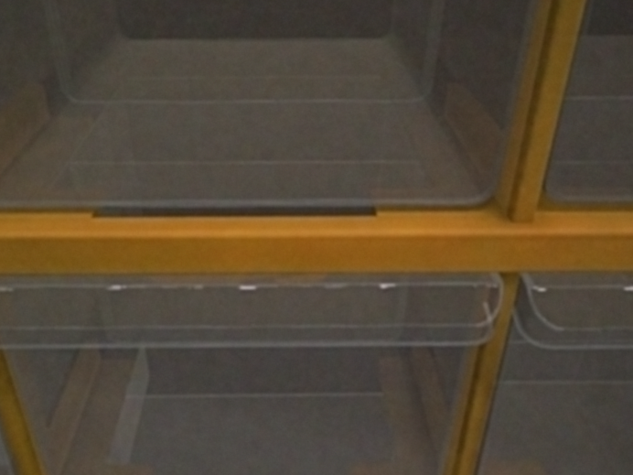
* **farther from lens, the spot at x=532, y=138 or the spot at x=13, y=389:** The spot at x=13, y=389.
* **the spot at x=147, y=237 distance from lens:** 12 cm.
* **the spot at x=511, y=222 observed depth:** 13 cm.
